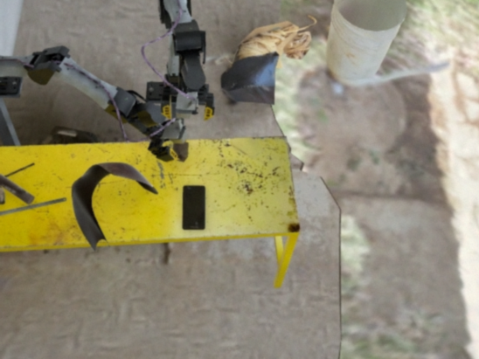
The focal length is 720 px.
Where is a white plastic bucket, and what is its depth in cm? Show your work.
Location: (375, 4)
Edge pixels: (330, 22), (396, 34)
Apparent span = sqrt((396 - 330)^2 + (34 - 22)^2) = 67 px
Physical span: about 30.4 cm
Depth = focal length * physical span / apparent span = 720 * 30.4 / 67 = 326.7 cm
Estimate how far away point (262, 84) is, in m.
2.963
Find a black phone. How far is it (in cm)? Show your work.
Location: (194, 199)
Edge pixels: (182, 207), (205, 207)
Apparent span = 205 - 182 = 23 px
Physical span: about 6.9 cm
Depth = focal length * physical span / apparent span = 720 * 6.9 / 23 = 216.0 cm
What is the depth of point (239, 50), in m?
3.122
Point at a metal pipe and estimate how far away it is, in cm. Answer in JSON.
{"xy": [17, 191], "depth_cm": 217.6}
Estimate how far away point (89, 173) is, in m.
2.144
